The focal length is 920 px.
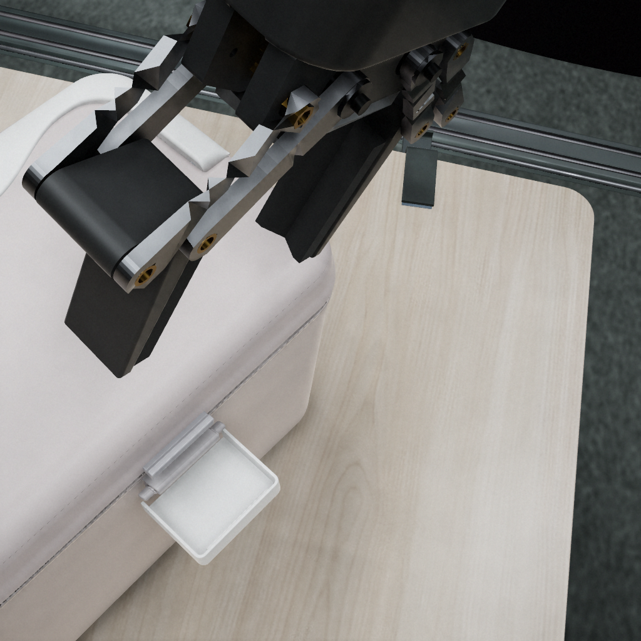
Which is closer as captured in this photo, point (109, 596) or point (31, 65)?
point (109, 596)

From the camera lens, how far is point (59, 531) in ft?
1.050

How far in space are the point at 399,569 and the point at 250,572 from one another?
7.4cm

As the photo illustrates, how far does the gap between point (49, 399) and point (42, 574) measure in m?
0.065

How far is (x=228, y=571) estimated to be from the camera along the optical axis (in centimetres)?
45.3

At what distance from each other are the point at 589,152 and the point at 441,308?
0.969 meters

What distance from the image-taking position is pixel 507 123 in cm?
142.7

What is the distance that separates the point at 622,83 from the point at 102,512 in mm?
1391

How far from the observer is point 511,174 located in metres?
1.401

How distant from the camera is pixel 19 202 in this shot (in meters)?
0.370

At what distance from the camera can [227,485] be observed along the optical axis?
1.201 ft

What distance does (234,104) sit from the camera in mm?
217

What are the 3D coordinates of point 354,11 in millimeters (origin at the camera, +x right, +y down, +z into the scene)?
(6, -58, 172)

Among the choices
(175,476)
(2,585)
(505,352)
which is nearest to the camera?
(2,585)

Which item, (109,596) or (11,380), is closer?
(11,380)

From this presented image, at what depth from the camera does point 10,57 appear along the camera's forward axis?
1.446 m

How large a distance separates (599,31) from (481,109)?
23.5 centimetres

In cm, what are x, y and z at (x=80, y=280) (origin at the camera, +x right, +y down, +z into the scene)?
(-6.2, -1.0, 23.8)

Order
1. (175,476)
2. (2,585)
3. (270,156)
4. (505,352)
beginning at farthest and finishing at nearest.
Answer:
(505,352), (175,476), (2,585), (270,156)

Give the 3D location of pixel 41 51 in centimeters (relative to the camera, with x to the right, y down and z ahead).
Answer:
(-43.7, -42.1, 143.5)

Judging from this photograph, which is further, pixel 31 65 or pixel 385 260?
pixel 31 65

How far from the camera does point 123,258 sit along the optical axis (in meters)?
0.188

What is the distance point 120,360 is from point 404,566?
262mm
